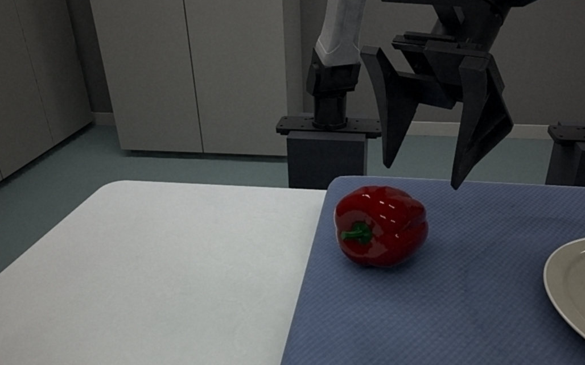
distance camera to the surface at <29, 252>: 0.60 m
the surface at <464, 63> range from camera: 0.39 m
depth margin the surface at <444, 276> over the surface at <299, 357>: 0.07 m
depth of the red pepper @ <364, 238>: 0.45 m
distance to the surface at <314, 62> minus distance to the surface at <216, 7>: -1.35 m
